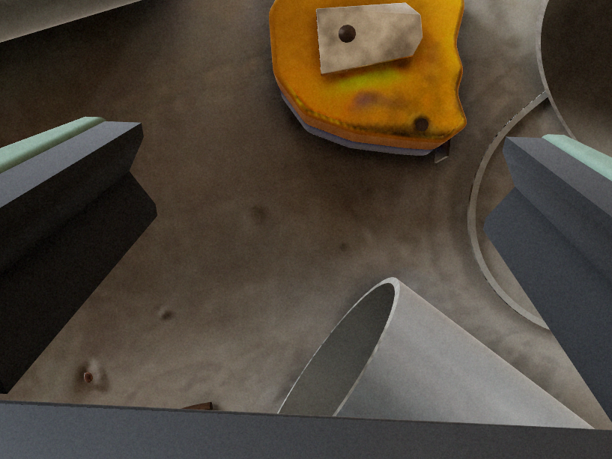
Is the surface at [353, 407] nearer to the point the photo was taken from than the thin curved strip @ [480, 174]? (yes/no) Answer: yes
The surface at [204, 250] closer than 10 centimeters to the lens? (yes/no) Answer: no
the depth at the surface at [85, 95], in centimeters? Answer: approximately 17.9 centimeters
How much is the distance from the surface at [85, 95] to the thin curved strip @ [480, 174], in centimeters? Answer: approximately 17.0 centimeters
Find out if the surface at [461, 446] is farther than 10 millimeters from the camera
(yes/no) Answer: yes
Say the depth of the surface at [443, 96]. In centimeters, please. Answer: approximately 14.1 centimeters
